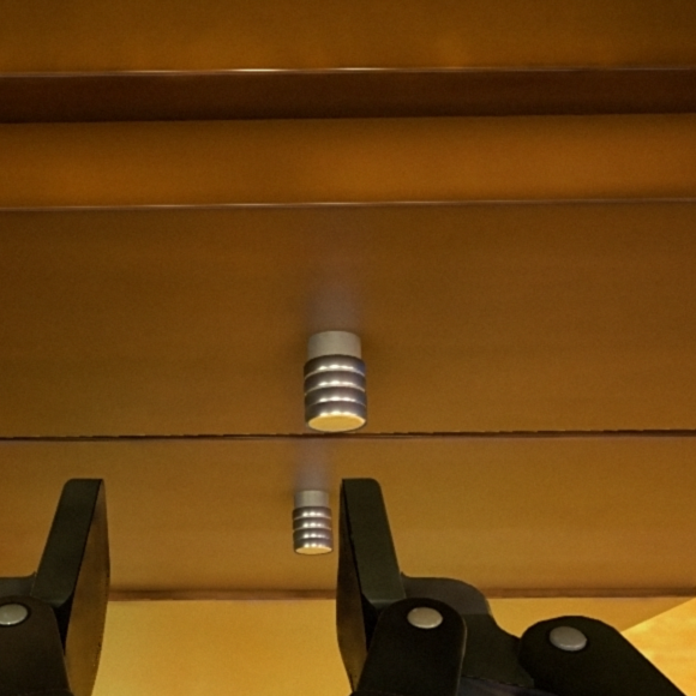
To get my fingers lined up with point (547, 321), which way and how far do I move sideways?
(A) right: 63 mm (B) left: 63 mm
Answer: (A)
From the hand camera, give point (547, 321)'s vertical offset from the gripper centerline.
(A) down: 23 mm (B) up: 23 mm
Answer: (B)
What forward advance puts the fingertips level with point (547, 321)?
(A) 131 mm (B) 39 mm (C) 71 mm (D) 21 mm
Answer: (B)
